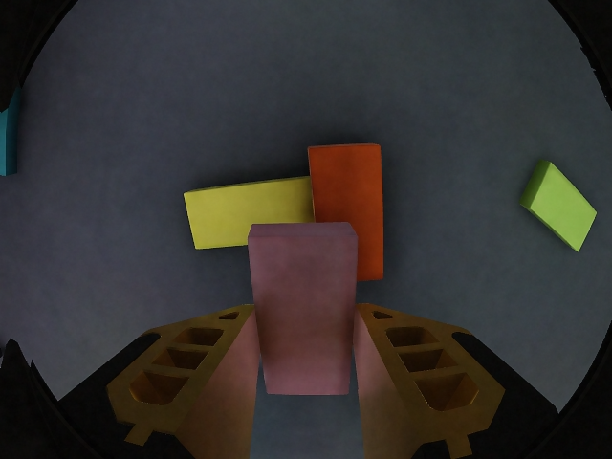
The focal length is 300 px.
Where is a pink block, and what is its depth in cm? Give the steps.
Pixel: (322, 258)
Opposite edges: (254, 308), (354, 308)
Apparent size = 354 - 254 = 100 px
Actual size ≈ 3.0 cm
Depth = focal length * actual size / apparent size = 300 * 3.0 / 100 = 9.0 cm
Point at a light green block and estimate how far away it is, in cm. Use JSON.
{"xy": [564, 221], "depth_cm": 13.7}
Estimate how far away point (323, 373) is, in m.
0.096
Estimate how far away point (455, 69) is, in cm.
12.8
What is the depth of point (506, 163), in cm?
14.1
